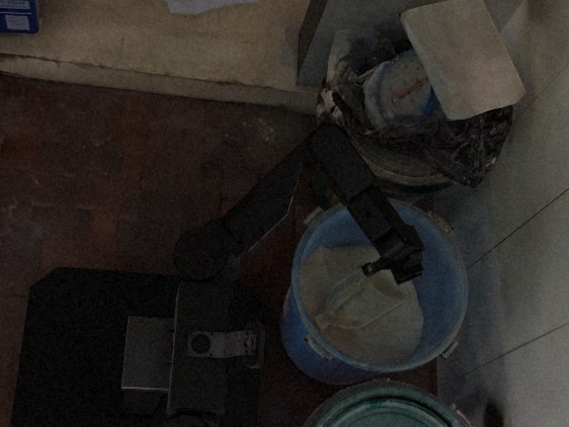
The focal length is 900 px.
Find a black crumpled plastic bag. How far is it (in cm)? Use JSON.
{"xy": [358, 97], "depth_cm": 241.3}
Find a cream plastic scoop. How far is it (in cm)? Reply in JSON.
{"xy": [355, 291], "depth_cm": 247.3}
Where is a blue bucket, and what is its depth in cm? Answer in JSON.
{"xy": [317, 359], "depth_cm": 242.6}
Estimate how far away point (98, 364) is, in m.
2.304
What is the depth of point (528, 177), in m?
2.258
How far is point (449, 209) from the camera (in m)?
2.827
